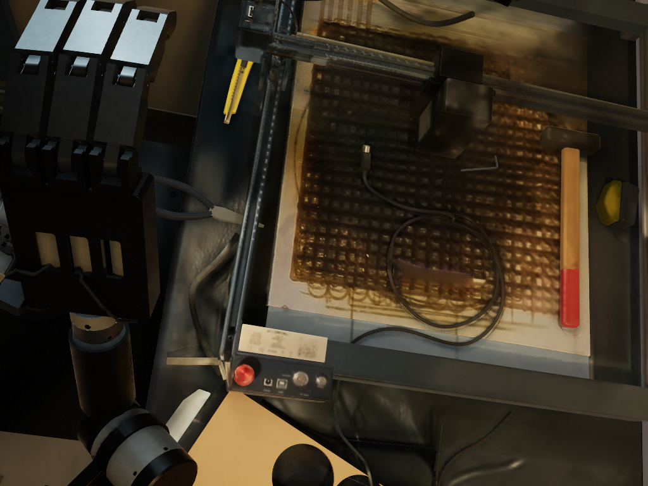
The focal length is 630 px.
please estimate depth for the hammer at [567, 284]
(in mm) Answer in JSON. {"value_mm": 853}
How long would a straight line from the grey handled pliers at [228, 216] to the wooden board at [233, 429] be, in mm? Answer in JSON. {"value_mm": 263}
Which has the larger distance to the camera, the wooden board at [233, 429] or the tape measure at [625, 197]? Answer in JSON. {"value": "tape measure"}
The long thin cable at [366, 148] is how far from the camera, in mm? Answer in JSON. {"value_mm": 861}
how far is it the tape measure at [625, 197] to the yellow utility knife at [237, 78]
(in mm) Answer in JSON. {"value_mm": 567}
How far away does the grey handled pliers at [228, 216] sit from the point where this was shot, in mm? Answer in JSON. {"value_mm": 806}
Pixel [313, 38] and pixel [620, 31]: which one is nearer to the camera? Answer in JSON. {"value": "pixel [313, 38]"}
How far is pixel [532, 171] from where the picture was taken, in mm? Answer in JSON. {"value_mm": 904}
